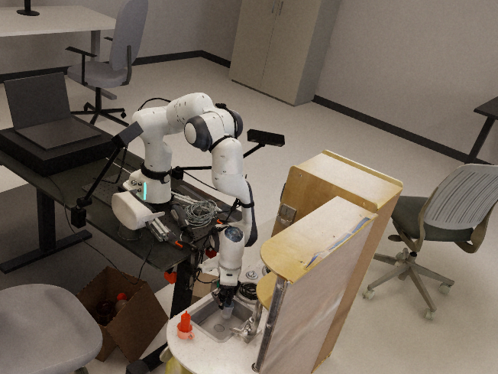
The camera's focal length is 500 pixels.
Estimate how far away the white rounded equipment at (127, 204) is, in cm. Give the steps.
True span ≈ 18.5 cm
Edge pixels: (113, 193), (151, 224)
Span in the image = √((151 - 113)² + (224 - 193)²) = 49 px
Distance = focal length · true span / span in the image = 500 · 18.5 / 49 = 188.8 cm
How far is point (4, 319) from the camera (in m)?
1.827
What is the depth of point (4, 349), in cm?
171.6
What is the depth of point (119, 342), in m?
2.292
